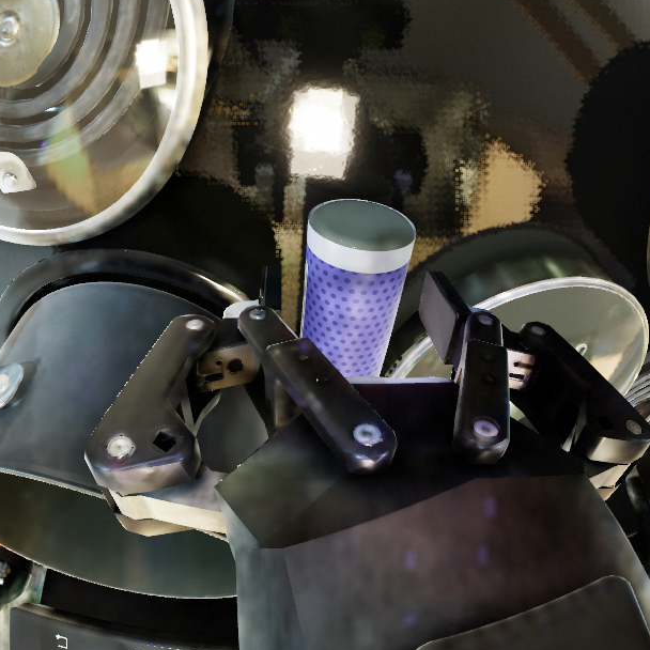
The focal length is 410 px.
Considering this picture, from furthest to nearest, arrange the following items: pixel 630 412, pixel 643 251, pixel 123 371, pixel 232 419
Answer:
pixel 643 251 > pixel 232 419 > pixel 123 371 > pixel 630 412

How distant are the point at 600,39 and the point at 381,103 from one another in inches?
4.46

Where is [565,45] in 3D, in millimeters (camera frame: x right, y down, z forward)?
(107, -123, 128)

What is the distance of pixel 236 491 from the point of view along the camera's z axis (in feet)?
0.235

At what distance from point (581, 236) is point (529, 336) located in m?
0.121

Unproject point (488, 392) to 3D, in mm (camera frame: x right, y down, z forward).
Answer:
(38, 16, 89)

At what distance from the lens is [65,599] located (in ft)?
1.001

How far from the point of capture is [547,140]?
6.30 inches

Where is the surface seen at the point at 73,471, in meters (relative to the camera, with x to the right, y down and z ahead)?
(-0.078, 0.046, 0.104)

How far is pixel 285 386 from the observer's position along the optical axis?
0.305ft

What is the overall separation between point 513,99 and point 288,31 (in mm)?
100

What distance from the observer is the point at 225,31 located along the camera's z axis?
124 millimetres

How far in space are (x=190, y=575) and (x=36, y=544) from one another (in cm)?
10.4

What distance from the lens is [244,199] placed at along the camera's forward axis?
17.5 centimetres

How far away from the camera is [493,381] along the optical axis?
93mm

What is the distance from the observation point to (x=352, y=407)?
8.2 centimetres

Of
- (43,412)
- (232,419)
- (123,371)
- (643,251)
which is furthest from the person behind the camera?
(643,251)

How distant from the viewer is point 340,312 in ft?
0.544

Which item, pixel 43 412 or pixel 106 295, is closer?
pixel 43 412

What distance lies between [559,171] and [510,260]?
0.182 feet

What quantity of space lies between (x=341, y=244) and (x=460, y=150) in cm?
7.5

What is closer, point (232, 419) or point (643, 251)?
point (232, 419)

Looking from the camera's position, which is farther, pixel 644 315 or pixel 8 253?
pixel 644 315
